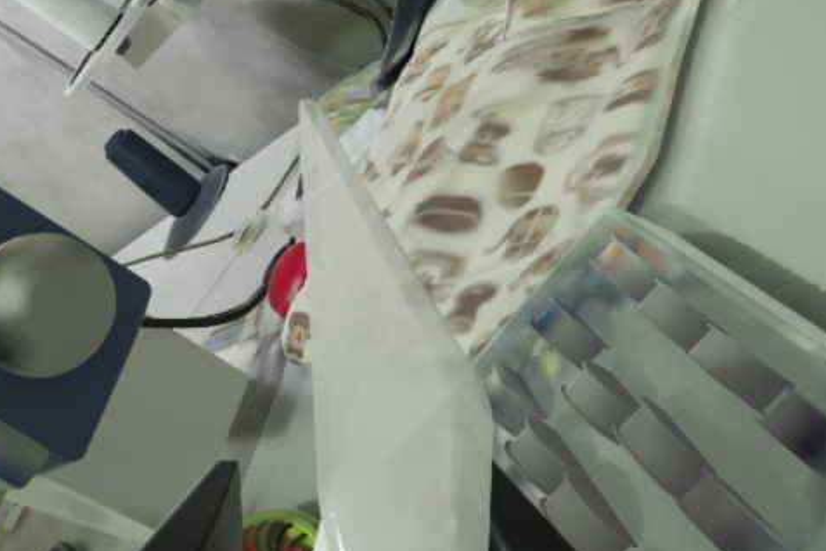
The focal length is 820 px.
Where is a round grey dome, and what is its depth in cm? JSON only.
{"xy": [52, 312], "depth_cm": 37.8}
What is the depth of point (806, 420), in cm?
14.0
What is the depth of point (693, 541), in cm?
15.6
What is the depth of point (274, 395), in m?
0.488
